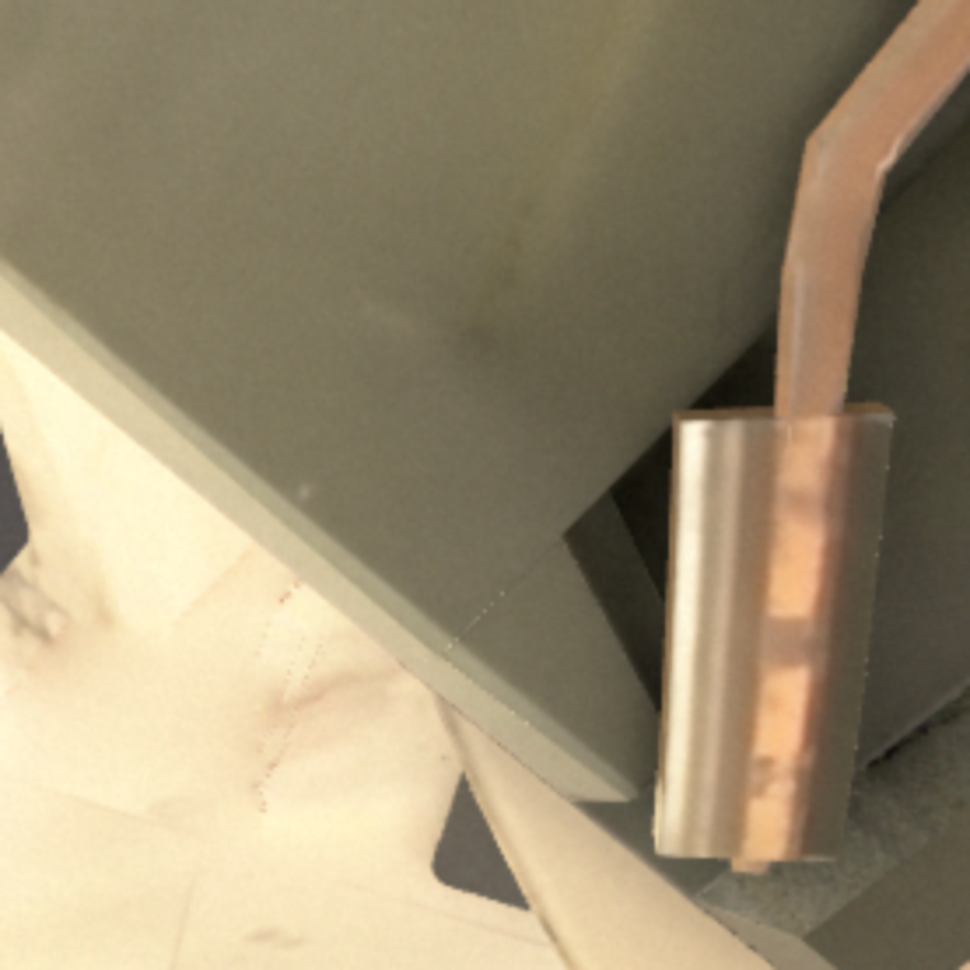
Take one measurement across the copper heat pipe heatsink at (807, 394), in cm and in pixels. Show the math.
True span ≈ 11.0 cm
Edge pixels: (707, 857), (884, 45)
Span in the image = sqrt((884 - 707)^2 + (857 - 45)^2) = 831 px
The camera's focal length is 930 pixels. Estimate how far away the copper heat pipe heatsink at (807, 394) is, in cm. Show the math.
Distance from the camera = focal length * true span / span in the image = 930 * 11.0 / 831 = 12.3 cm
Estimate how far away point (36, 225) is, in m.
0.132
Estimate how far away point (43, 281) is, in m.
0.134
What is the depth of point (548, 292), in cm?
12.3
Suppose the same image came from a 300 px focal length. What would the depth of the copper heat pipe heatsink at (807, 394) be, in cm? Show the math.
Distance from the camera = focal length * true span / span in the image = 300 * 11.0 / 831 = 4.0 cm
